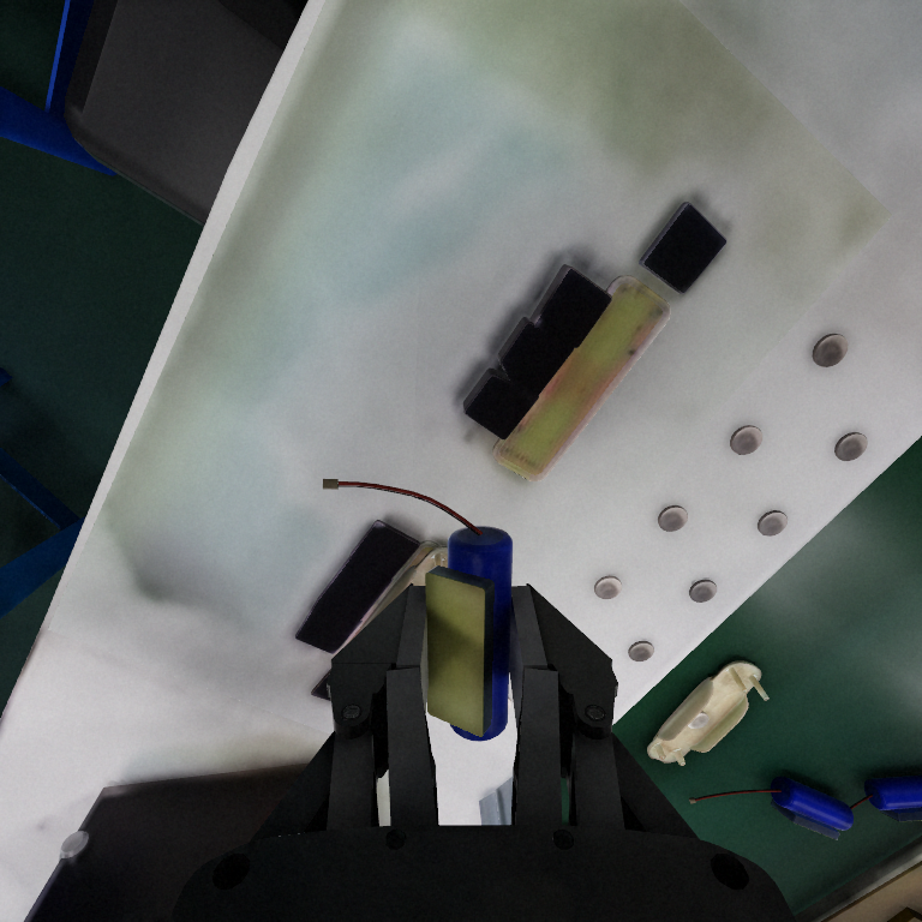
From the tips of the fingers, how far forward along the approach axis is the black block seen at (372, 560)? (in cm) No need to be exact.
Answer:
10 cm
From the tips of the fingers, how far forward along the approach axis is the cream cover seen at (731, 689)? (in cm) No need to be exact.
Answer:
13 cm
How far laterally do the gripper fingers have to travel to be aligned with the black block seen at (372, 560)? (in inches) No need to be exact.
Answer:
Left 2 in
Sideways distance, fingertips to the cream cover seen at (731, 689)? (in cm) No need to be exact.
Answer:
Right 17 cm
